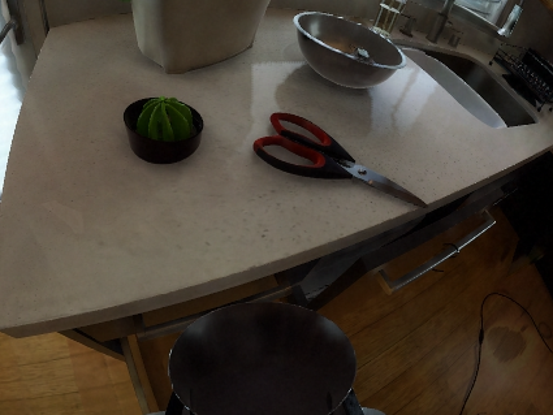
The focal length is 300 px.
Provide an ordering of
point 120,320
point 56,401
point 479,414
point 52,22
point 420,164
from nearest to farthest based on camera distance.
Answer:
1. point 120,320
2. point 420,164
3. point 52,22
4. point 56,401
5. point 479,414

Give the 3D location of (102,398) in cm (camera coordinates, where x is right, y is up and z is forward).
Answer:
(-59.7, -69.1, 77.7)

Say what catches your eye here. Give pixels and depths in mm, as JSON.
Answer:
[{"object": "scissors", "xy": [314, 148], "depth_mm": 326}, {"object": "shiny metal container", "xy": [281, 411], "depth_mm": 179}, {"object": "silver bowl", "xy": [327, 48], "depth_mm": 378}, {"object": "compost bin", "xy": [212, 16], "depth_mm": 329}]

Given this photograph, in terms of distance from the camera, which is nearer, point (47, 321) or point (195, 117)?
point (47, 321)

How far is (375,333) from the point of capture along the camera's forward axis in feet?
3.855

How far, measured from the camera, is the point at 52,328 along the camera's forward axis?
0.616 feet

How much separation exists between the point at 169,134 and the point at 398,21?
3.209 feet

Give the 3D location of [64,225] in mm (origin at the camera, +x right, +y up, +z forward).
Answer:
(-190, -18, 220)

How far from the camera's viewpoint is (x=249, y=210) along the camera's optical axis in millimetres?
278

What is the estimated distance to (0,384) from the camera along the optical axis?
64.2 centimetres

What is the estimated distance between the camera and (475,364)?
1163mm

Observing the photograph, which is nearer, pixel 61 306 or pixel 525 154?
pixel 61 306

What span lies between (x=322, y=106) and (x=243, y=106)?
11.6 cm

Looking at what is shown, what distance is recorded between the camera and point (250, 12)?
37.9 centimetres

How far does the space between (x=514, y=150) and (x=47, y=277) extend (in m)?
0.846

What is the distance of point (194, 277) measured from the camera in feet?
0.748

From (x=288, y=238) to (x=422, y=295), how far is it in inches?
53.24

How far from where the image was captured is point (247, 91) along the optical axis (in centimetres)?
38.9
